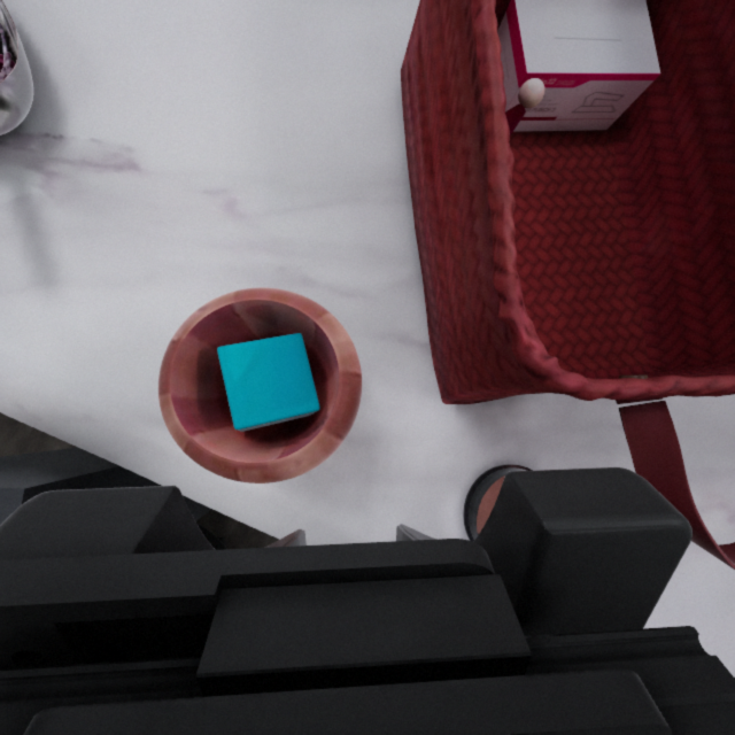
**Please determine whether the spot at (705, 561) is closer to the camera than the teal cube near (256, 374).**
No.

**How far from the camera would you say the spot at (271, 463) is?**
16.1 cm.

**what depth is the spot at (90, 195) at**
32.3 cm.

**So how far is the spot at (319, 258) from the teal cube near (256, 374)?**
19.6 cm.

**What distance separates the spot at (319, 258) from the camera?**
33.7 cm.

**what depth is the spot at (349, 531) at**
31.3 cm.

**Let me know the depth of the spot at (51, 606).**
3.5 cm.

